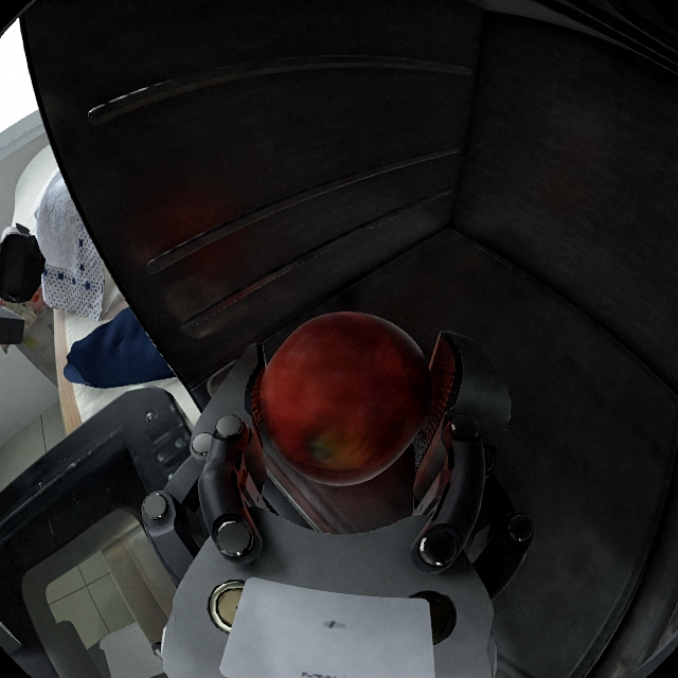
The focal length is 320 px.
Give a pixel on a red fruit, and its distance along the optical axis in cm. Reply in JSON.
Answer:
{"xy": [322, 405], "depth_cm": 8.5}

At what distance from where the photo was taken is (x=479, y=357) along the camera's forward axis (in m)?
0.09

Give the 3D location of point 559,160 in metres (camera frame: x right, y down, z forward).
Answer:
(0.149, -0.120, 0.152)

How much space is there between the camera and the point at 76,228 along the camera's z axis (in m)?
0.23

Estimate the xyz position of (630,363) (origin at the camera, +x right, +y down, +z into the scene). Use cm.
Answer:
(21.8, 1.9, 16.4)

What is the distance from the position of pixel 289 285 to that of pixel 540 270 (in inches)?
7.66

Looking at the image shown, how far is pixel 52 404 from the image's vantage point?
1.12 meters

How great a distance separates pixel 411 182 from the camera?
188mm

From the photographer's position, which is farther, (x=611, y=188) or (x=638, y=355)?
(x=638, y=355)

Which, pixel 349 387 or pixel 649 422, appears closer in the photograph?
pixel 349 387

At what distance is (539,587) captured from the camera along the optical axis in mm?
90

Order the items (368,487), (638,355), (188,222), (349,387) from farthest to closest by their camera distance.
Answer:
(638,355), (368,487), (188,222), (349,387)

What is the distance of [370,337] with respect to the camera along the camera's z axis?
0.09 m

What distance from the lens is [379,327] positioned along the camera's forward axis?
0.326 feet

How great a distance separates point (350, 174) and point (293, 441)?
0.13 meters

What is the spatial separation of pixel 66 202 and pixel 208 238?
27.6 centimetres

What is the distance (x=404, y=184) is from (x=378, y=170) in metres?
0.04

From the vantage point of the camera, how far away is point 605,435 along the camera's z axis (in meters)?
0.13
